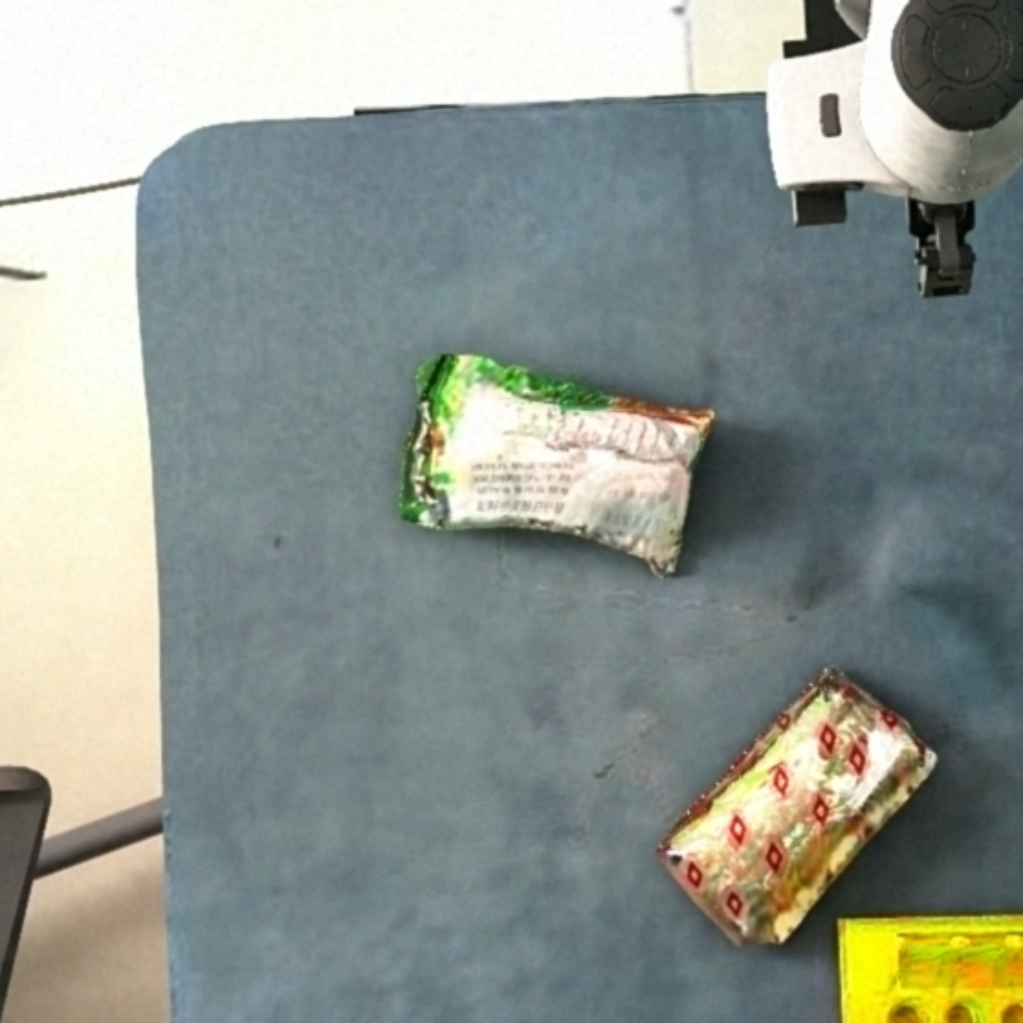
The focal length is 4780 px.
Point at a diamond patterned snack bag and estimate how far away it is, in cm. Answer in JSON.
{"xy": [827, 736], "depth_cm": 278.4}
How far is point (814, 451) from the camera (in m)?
2.842
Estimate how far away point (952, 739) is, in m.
2.821
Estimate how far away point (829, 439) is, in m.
2.841
